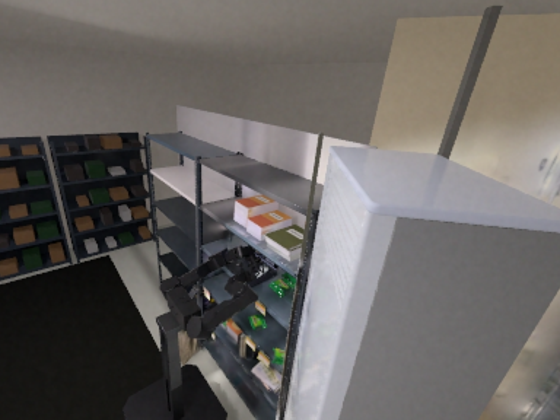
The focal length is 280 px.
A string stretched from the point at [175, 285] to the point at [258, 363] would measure 3.1 ft.
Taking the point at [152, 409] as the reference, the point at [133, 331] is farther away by 2.8 ft.
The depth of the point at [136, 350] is 8.7 ft.
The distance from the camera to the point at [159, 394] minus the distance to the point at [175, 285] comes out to 1.0 ft.
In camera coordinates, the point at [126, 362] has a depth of 8.3 ft.
